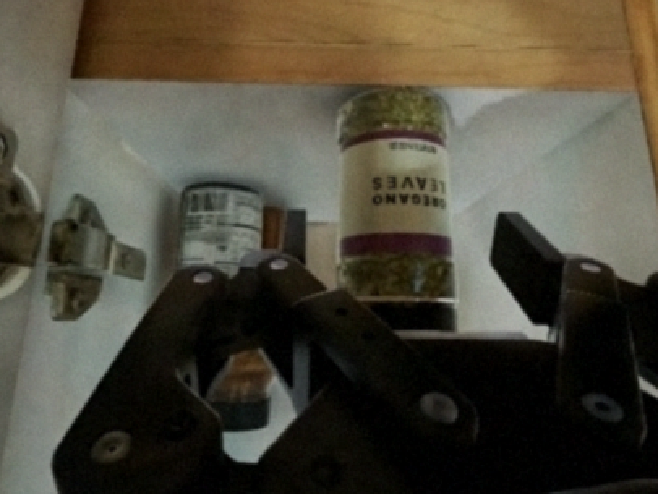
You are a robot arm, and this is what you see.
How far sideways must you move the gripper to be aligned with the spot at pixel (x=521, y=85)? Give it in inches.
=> 1.9 to the right
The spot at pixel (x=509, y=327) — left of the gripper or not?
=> No.
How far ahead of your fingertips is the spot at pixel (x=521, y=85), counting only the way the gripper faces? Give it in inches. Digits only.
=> 1.0
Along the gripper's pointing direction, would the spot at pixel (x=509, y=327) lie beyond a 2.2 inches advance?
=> Yes.
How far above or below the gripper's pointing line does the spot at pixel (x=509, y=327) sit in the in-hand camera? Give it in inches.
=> 4.3 down
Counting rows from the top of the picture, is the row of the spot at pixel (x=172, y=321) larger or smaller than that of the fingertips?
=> Larger.
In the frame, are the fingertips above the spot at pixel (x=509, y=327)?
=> Yes.
